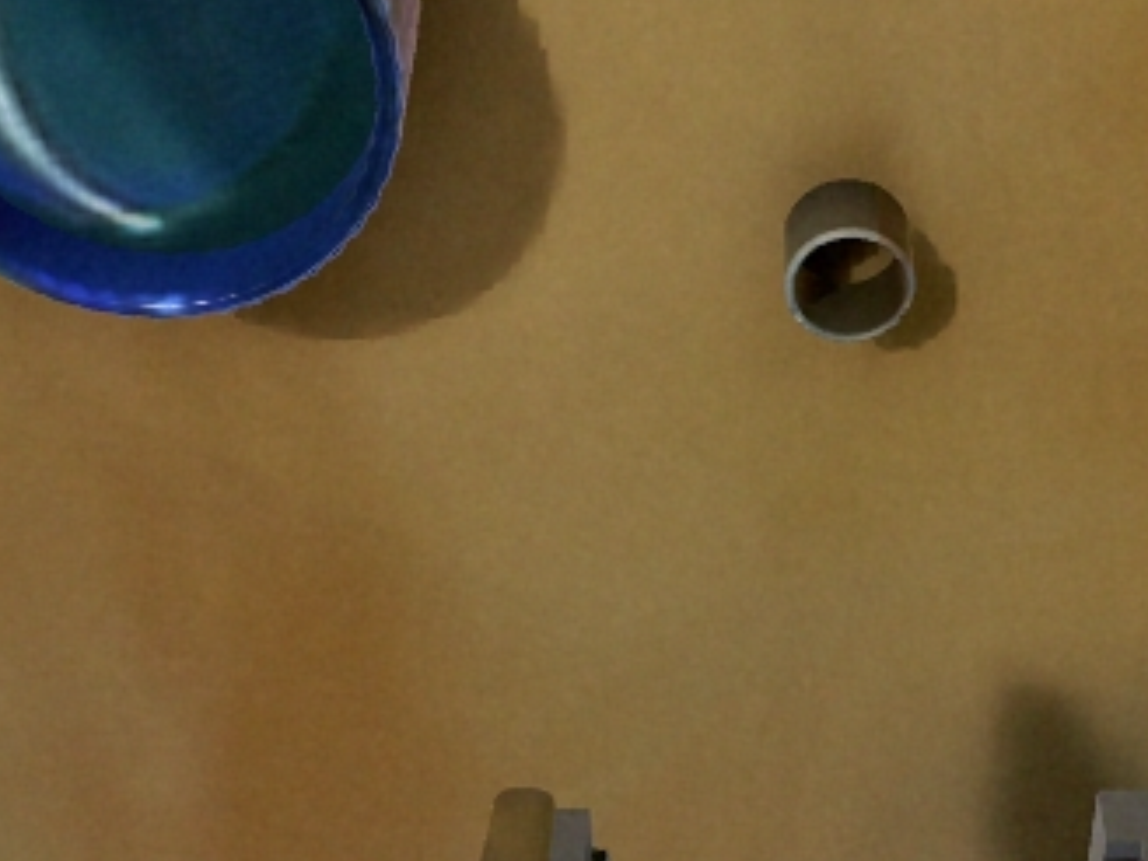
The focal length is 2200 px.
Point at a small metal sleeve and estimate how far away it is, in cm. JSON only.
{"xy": [876, 215], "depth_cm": 18.0}
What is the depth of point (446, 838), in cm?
23.6
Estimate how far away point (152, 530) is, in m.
0.208
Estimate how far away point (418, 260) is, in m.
0.189
